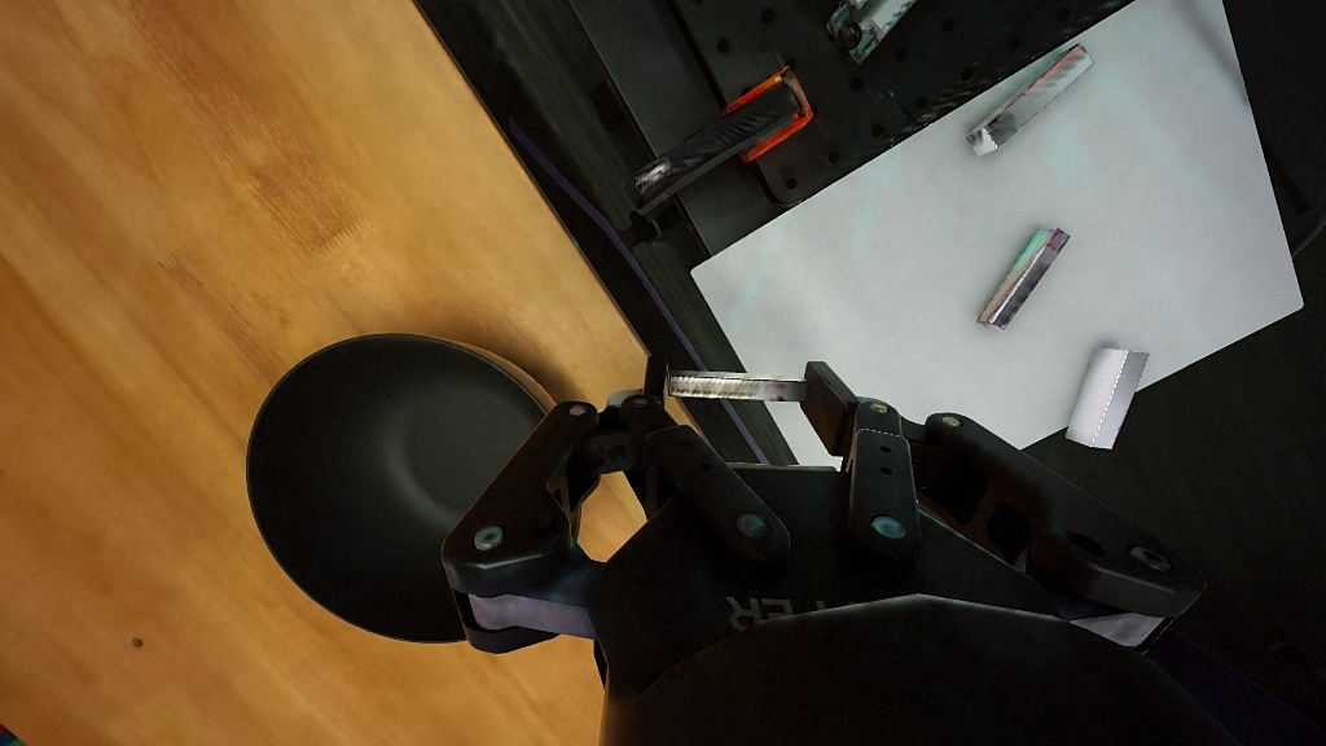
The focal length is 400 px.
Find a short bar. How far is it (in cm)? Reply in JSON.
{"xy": [798, 394], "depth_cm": 16.2}
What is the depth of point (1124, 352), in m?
0.223
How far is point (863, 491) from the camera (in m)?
0.082
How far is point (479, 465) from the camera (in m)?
0.264
